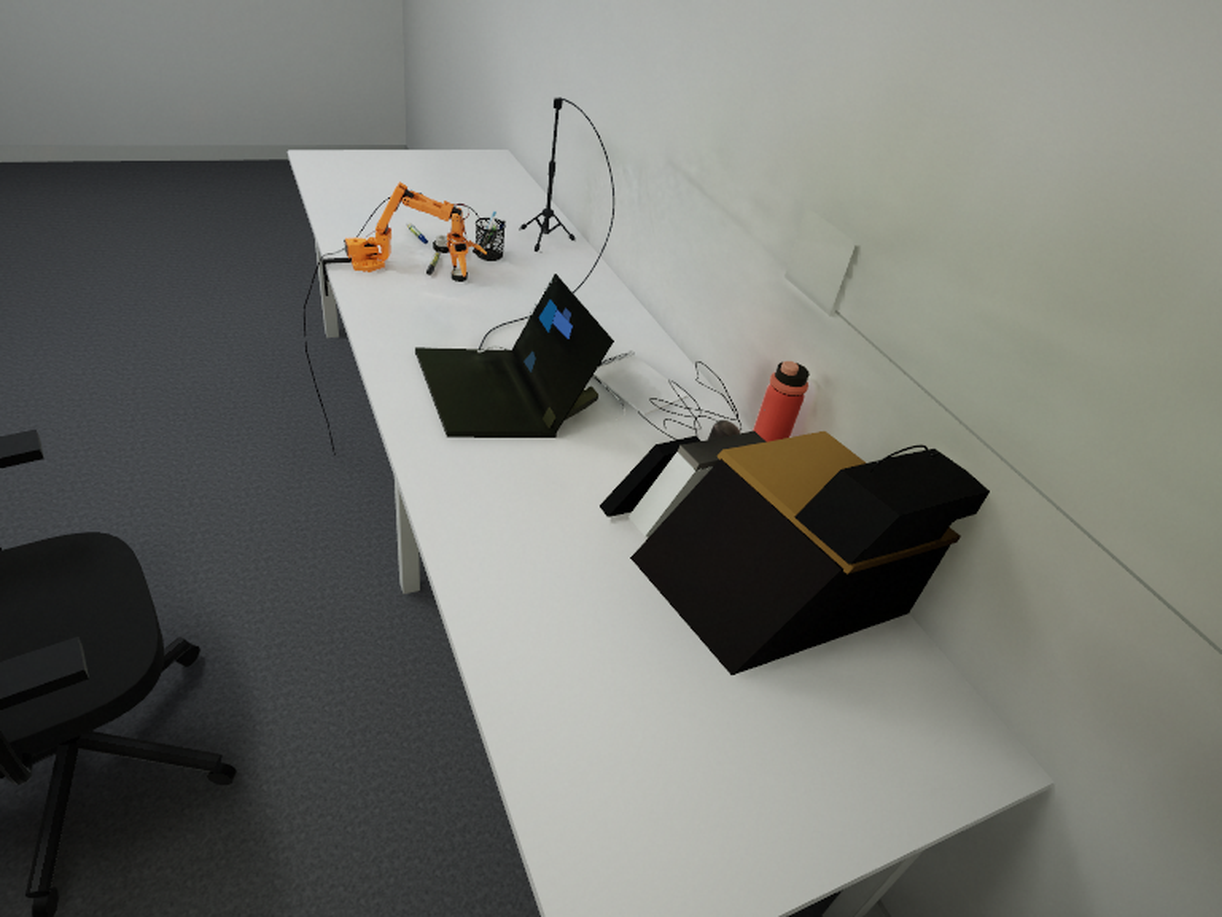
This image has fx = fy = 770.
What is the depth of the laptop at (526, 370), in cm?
170.5
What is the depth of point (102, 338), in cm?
296.9
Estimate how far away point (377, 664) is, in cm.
205.1
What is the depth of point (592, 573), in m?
1.432
